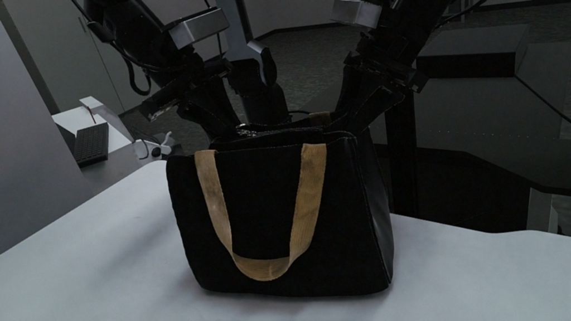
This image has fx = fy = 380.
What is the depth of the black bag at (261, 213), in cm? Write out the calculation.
Real span ≈ 27.8 cm
Opposite edges: (178, 228), (387, 192)
Span in pixels = sqrt((387 - 178)^2 + (228 - 192)^2) = 212 px
Depth = focal length * real span / span in pixels = 380 * 27.8 / 212 = 49.8 cm
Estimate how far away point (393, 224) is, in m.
0.544
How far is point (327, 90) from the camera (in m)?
1.114
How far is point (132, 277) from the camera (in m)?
0.566
